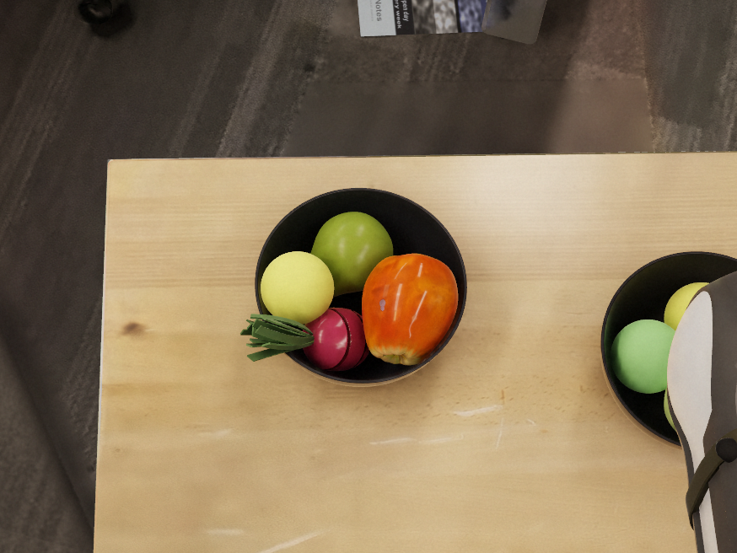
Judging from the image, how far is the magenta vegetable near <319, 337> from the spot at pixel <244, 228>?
Approximately 5.9 in
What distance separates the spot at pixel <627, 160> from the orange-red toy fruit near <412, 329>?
Approximately 11.5 in
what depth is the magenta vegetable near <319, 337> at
Approximately 43.3 in
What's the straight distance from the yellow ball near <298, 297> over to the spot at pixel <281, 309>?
Approximately 0.7 in
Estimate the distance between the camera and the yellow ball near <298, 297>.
Approximately 42.8 in
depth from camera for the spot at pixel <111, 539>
Approximately 42.9 in
